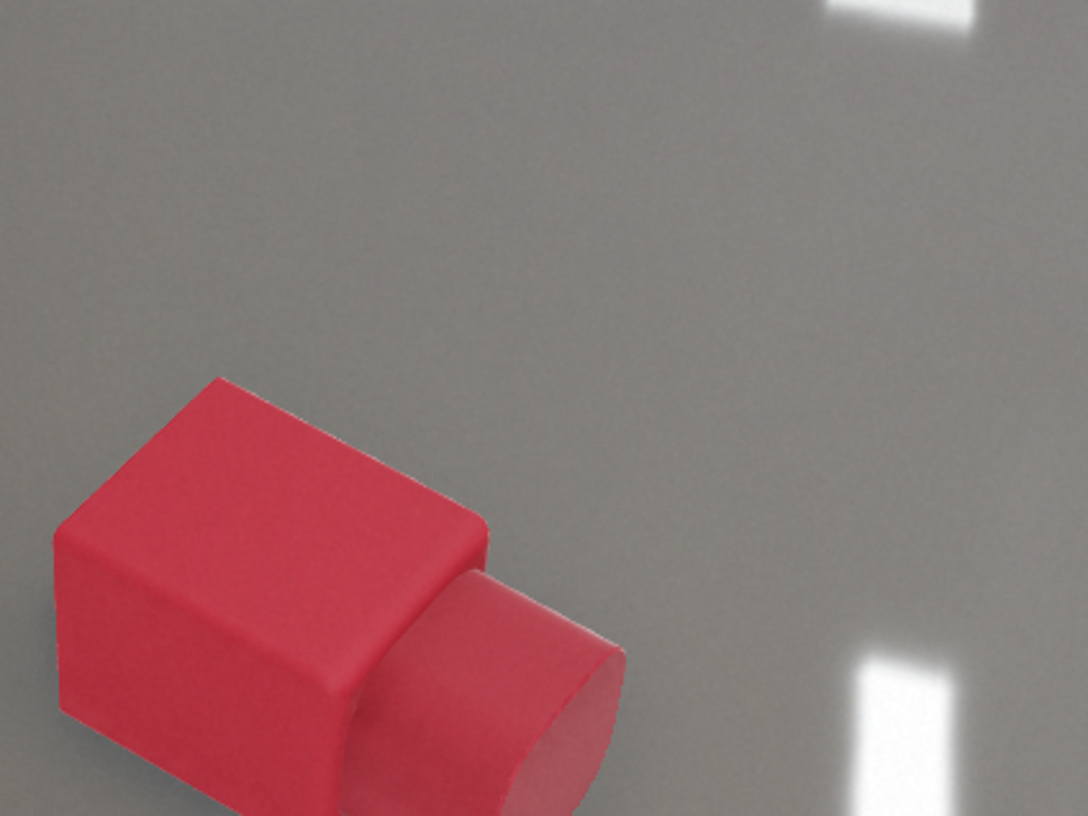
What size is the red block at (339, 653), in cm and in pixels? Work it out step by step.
Physical size ≈ 6.5 cm
Opposite edges: (82, 504), (584, 795)
Size in the image = sqrt((584 - 82)^2 + (795 - 504)^2) = 580 px
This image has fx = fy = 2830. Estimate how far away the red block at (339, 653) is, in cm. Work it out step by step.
Depth = focal length * physical size / size in the image = 2830 * 6.5 / 580 = 31.7 cm
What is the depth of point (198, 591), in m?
0.306
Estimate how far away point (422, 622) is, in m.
0.309
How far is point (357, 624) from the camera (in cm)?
30.5
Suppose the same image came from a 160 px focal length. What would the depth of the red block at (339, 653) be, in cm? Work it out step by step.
Depth = focal length * physical size / size in the image = 160 * 6.5 / 580 = 1.8 cm
